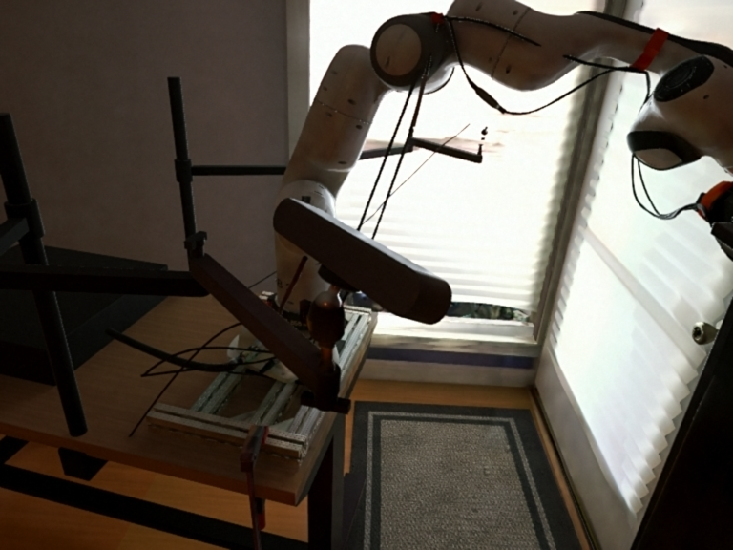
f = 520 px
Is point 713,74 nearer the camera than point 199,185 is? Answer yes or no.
yes
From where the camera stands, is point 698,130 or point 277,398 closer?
point 698,130
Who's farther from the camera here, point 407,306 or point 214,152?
point 214,152
